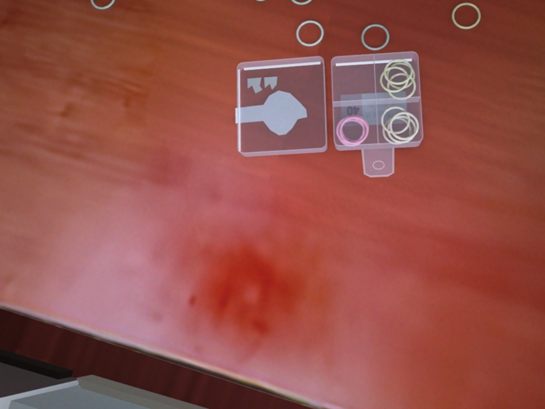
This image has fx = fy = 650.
the clear plastic box located at (285, 119) depth estimate: 0.473 meters.
the point at (343, 141) depth: 0.458 meters.
distance from camera to the point at (91, 2): 0.511 meters.
line length the clear plastic box located at (285, 119) to the point at (91, 2): 0.185 meters.
